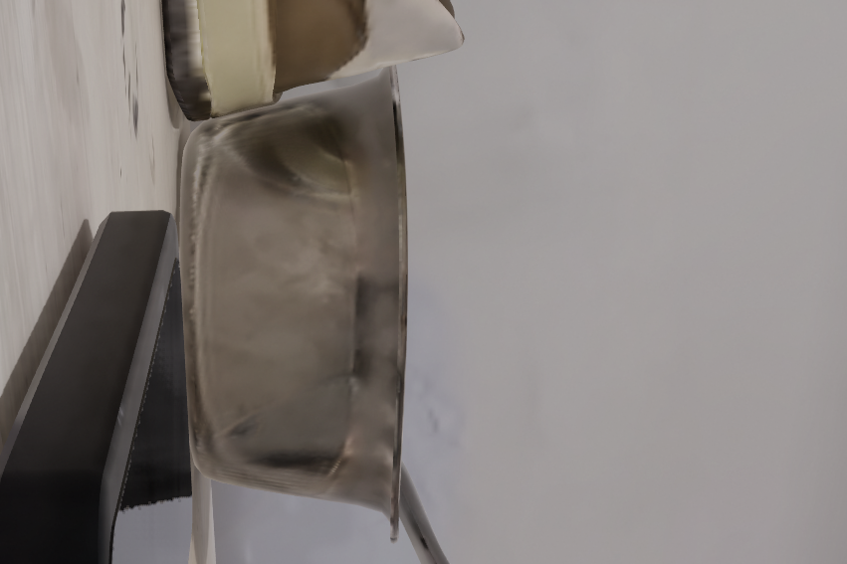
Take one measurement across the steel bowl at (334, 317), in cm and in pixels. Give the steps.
Physical span ≈ 16.8 cm
Edges: (294, 97), (294, 495)
Span in pixels = 495 − 97 = 398 px
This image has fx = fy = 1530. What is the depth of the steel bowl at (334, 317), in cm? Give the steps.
Depth = focal length × physical span / span in pixels = 1530 × 16.8 / 398 = 64.6 cm
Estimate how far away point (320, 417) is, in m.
0.618
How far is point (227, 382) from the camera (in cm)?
61.7
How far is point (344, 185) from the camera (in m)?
0.604
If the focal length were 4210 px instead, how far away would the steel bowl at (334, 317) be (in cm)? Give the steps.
Depth = focal length × physical span / span in pixels = 4210 × 16.8 / 398 = 177.7 cm
